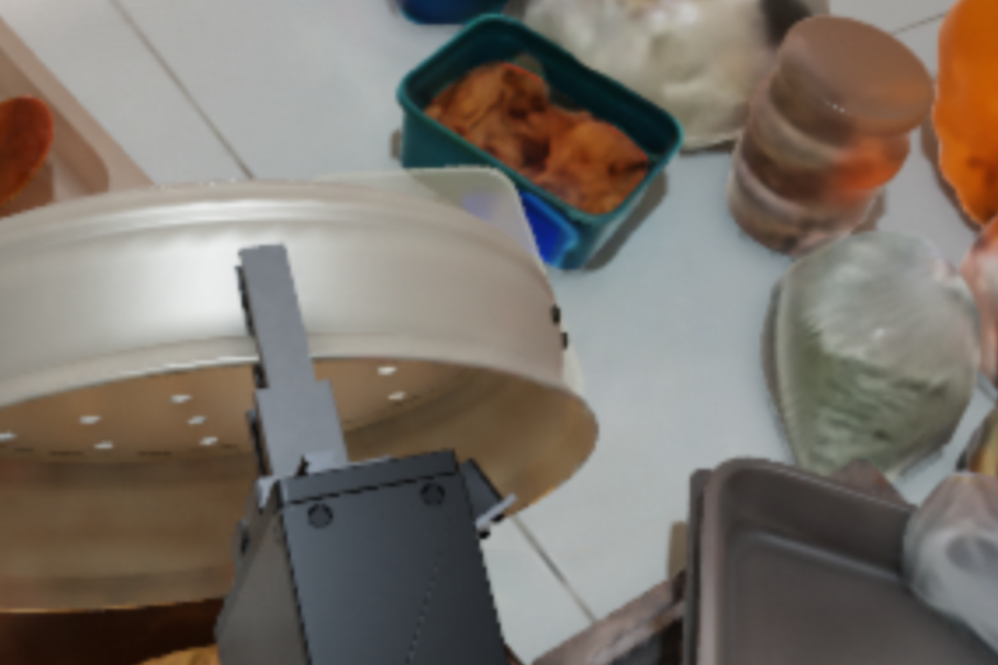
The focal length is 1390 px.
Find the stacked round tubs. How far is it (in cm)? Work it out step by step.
Pixel: (835, 155)
Edge pixels: (769, 247), (878, 28)
Span in the image = √((878 − 769)² + (247 − 28)²) = 245 px
Physical span ≈ 19.2 cm
Distance = focal length × physical span ÷ span in the image = 1390 × 19.2 ÷ 245 = 108.9 cm
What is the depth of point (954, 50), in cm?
118.6
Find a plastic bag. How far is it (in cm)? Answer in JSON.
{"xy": [978, 565], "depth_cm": 82.8}
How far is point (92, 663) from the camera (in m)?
0.718
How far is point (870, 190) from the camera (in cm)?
107.6
